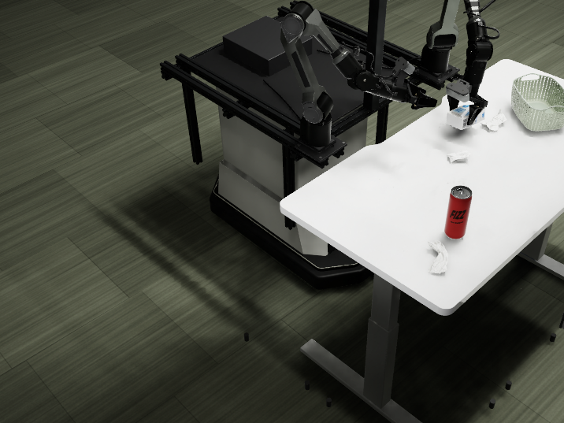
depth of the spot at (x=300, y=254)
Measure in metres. 2.76 m
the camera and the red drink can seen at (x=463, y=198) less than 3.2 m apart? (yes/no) yes
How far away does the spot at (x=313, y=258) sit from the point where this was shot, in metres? 2.74 m
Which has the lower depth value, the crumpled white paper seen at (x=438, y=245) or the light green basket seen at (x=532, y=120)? the crumpled white paper
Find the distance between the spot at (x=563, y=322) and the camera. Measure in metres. 2.51 m
